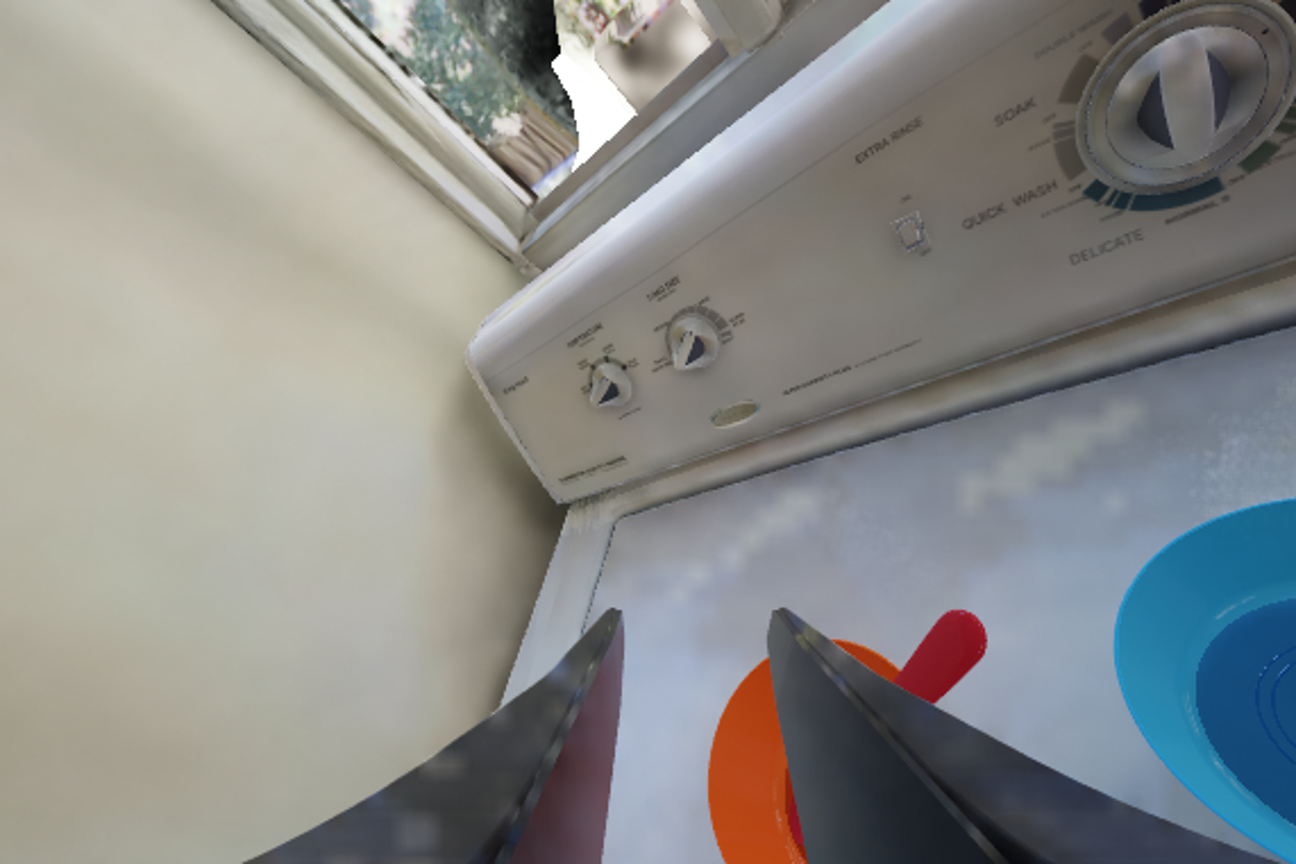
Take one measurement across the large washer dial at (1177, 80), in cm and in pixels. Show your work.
Physical span ≈ 6.7 cm
Edge pixels: (1146, 33), (1229, 158)
Span in pixels = √((1229 − 1146)² + (158 − 33)²) = 150 px
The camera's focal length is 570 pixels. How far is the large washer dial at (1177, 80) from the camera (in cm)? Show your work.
Distance = focal length × physical span ÷ span in pixels = 570 × 6.7 ÷ 150 = 25.5 cm
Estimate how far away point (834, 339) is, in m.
0.384
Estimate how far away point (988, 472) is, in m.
0.330
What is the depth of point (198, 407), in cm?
46.3
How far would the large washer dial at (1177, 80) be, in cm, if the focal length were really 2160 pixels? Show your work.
Distance = focal length × physical span ÷ span in pixels = 2160 × 6.7 ÷ 150 = 96.5 cm
